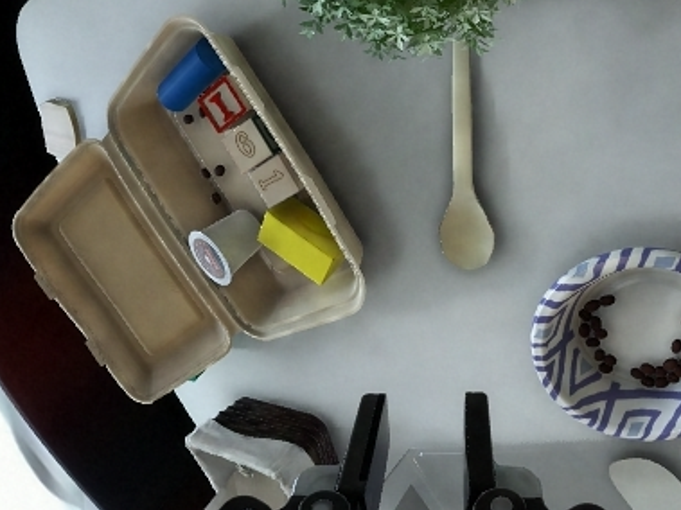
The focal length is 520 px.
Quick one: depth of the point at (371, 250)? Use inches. About 15 inches
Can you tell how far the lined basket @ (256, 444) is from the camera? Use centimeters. About 49 centimeters
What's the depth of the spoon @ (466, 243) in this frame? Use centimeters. About 33 centimeters
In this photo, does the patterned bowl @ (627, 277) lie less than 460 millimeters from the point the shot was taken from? Yep
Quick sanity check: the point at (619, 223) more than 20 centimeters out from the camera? Yep
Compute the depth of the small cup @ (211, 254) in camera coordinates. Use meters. About 0.39 meters
